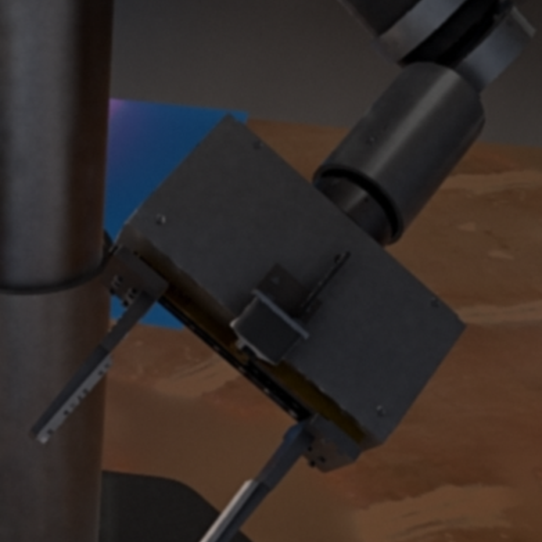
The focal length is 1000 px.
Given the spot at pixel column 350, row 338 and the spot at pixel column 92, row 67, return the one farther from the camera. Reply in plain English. My answer is the spot at pixel column 92, row 67.
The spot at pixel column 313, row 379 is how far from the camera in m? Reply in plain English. About 0.427 metres from the camera.
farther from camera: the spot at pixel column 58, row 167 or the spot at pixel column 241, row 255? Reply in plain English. The spot at pixel column 58, row 167 is the farther one.
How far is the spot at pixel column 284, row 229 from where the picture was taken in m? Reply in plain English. The depth is 0.445 metres.
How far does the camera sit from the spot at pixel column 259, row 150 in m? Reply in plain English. About 0.453 metres.
